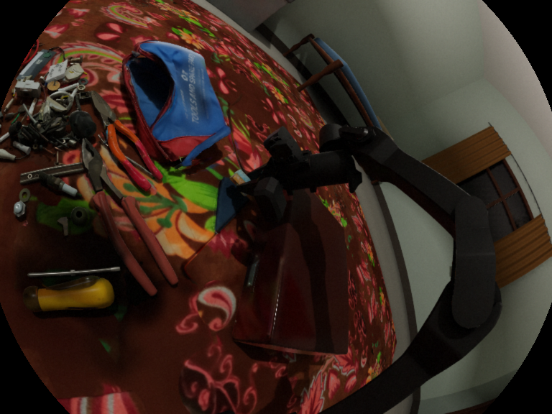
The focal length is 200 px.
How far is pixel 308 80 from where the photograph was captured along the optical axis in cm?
133.5

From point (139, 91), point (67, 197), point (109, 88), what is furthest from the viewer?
point (139, 91)

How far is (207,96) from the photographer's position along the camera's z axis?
36.3 cm

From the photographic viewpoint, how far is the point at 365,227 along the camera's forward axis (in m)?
1.29

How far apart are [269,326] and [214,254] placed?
0.15 m

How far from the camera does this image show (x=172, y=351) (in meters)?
0.20

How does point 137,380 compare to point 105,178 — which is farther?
point 105,178

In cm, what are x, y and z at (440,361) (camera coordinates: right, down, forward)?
(12.1, 11.4, 8.0)

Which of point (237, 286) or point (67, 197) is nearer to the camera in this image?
point (67, 197)

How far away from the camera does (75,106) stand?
0.18 meters

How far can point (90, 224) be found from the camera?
0.18 meters

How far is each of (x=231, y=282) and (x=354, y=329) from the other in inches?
22.88

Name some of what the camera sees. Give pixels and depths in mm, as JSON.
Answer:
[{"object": "yellow handled screwdriver", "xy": [90, 285], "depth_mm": 138}, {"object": "thin metal rod", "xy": [113, 269], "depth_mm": 186}, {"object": "maroon case", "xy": [307, 254], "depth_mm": 381}, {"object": "orange red handled pliers", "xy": [104, 116], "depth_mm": 220}, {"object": "salmon-red handled pliers", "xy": [91, 160], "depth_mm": 191}]

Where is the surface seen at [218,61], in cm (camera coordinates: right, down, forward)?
(-21.9, -55.9, 61.1)

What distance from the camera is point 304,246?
1.256 feet

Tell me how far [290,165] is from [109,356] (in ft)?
1.23

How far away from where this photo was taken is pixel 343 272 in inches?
19.08

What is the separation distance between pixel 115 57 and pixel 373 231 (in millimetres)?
1803
